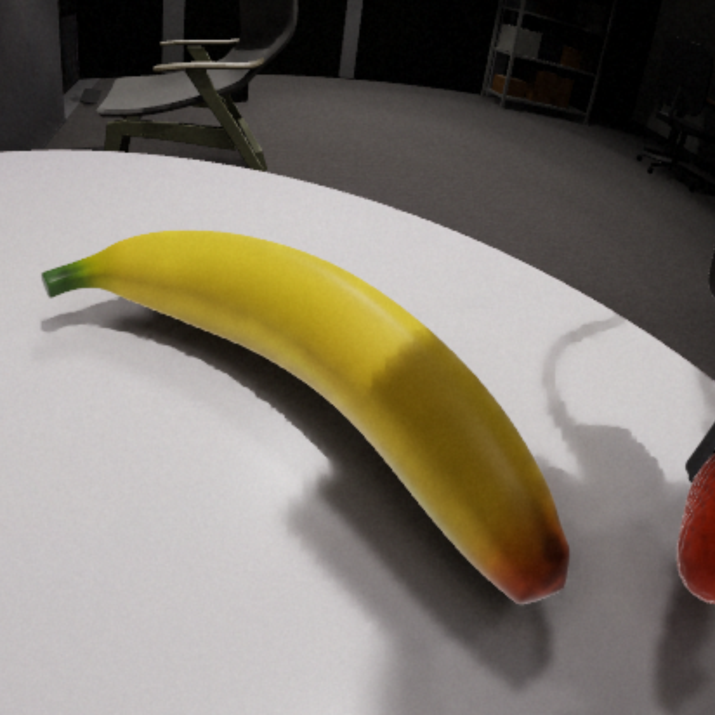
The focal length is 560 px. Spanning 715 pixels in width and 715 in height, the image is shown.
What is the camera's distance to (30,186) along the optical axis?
0.277 metres

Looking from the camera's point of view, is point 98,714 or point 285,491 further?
point 285,491

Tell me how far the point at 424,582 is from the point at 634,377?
0.137 meters

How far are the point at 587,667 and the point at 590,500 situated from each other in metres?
0.055

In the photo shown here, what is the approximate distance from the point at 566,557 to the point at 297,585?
62 millimetres

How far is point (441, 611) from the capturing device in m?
0.121

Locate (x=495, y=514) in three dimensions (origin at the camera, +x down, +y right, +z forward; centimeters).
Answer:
(3.4, 3.1, 11.6)

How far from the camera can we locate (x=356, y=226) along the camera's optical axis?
0.903 ft

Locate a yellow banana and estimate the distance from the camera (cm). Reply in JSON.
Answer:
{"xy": [367, 356], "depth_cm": 14.1}

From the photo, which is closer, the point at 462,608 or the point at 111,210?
the point at 462,608

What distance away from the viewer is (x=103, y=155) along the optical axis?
32.5cm

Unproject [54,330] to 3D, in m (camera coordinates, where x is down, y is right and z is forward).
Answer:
(-0.011, -0.108, 0.178)

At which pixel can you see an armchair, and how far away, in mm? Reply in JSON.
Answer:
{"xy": [235, 66], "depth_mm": 1686}

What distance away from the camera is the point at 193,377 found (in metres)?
0.171

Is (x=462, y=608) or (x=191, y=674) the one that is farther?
(x=462, y=608)

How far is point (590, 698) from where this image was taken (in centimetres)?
10.5

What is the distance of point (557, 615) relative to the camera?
12.3 centimetres

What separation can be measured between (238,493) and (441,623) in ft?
0.201

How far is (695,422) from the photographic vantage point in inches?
7.62
